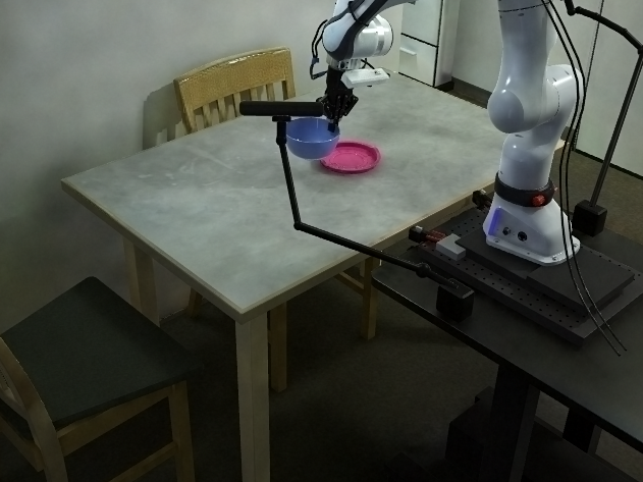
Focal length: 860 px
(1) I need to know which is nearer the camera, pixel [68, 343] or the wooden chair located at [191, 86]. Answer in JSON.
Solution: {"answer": "pixel [68, 343]"}
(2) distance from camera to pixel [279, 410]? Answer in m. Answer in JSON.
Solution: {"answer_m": 2.62}
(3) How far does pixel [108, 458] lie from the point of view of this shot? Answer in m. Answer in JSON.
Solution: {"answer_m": 2.45}
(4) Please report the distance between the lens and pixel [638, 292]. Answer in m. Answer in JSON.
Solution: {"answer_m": 1.89}
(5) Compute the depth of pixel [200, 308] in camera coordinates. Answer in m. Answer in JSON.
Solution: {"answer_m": 3.03}
